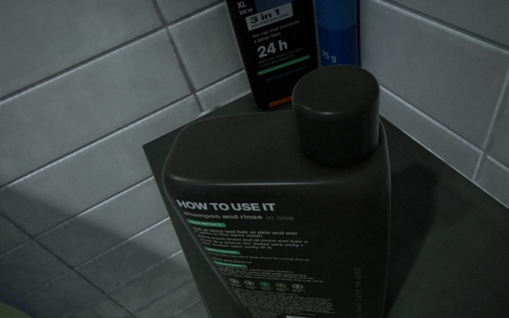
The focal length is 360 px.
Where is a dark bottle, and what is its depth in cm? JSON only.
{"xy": [280, 262], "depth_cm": 14.8}
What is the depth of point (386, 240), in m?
0.13
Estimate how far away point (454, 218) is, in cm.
24.1
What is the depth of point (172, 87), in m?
0.35
